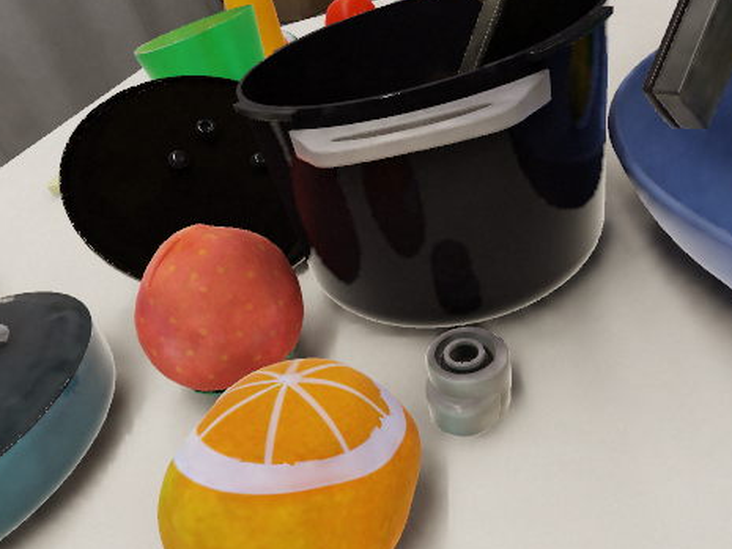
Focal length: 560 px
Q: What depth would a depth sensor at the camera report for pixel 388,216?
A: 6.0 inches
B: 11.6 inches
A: A: 6.0 inches
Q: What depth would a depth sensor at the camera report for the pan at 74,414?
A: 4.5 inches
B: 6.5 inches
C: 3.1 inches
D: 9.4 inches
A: B: 6.5 inches
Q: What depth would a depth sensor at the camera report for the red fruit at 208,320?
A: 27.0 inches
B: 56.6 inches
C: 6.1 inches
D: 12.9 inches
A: C: 6.1 inches
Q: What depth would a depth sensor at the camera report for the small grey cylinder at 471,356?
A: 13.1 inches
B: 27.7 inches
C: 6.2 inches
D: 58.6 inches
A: C: 6.2 inches
